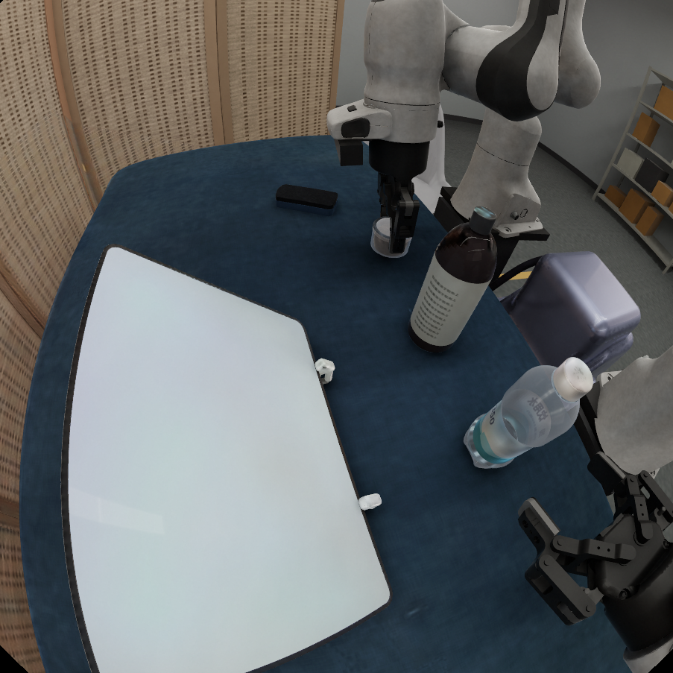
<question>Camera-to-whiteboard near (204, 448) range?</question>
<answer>about 181 mm</answer>
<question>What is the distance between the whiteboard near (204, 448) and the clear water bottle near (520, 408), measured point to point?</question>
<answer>about 226 mm</answer>
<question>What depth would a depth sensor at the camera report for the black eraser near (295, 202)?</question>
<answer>about 534 mm</answer>
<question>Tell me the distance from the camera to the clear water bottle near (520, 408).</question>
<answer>about 215 mm</answer>
